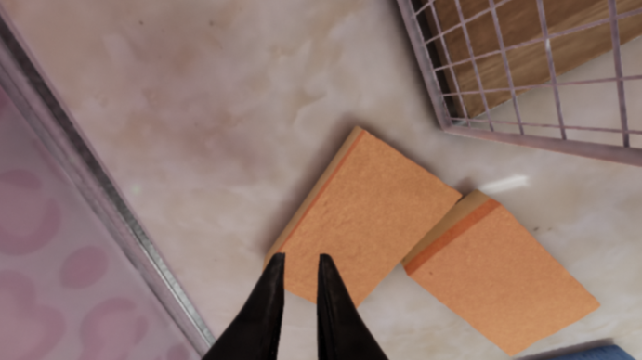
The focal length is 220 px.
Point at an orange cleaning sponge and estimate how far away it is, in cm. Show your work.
Pixel: (484, 246)
Endpoints: (463, 319), (539, 243)
Apparent size = √((539 − 463)² + (319 − 243)²) = 107 px
True size ≈ 6.7 cm
Distance = focal length × true size ÷ apparent size = 220 × 6.7 ÷ 107 = 13.8 cm
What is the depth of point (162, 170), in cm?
13.8
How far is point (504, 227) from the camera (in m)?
0.122
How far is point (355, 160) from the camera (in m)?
0.114
